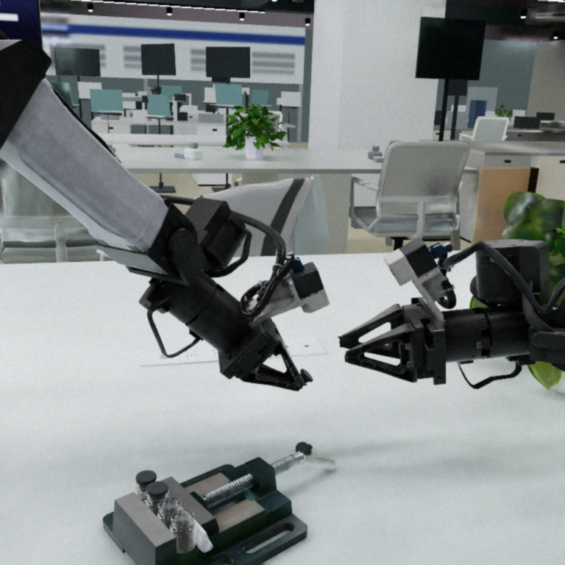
Next, the distance between the black bench vise located at x=142, y=527 and the clear glass vial located at x=184, y=532.
A: 0.038 m
B: 0.018 m
Answer:
A
How far away from the viewer does the surface at x=471, y=353 sit?
A: 1.217 m
B: 0.665 m
Answer:
B
Find the real distance, not the image one, between the surface at x=226, y=513 and the surface at x=471, y=353.
A: 0.628 m
B: 0.304 m
Answer:
B
Which object, the surface at x=344, y=350 or the black bench vise located at x=142, y=527, has more distance to the camera?
A: the surface at x=344, y=350
B: the black bench vise located at x=142, y=527
Answer:
A
what is the distance from camera to the surface at x=404, y=443 minus the distance to the clear glass vial located at x=184, y=532
A: 0.349 m
B: 0.230 m
Answer:
B
Looking at this photo, what's the depth of the surface at x=382, y=382?
A: 0.575 m
B: 0.906 m
Answer:
B
What is the distance between the camera and the surface at x=31, y=336?
A: 0.225 m
B: 0.481 m
C: 1.030 m
D: 0.105 m
Answer:
C
